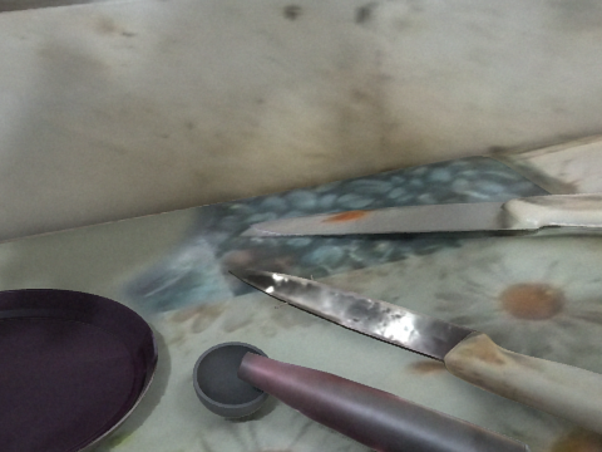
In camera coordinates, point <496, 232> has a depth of 51.0 centimetres.
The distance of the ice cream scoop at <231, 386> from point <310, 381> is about 5.8 centimetres.
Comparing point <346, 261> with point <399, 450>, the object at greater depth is point <346, 261>.
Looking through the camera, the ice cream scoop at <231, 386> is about 38.6 centimetres away.
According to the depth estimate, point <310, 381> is 34.7 centimetres from the camera.
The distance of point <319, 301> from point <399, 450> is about 12.7 centimetres.
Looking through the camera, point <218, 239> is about 50.5 centimetres away.
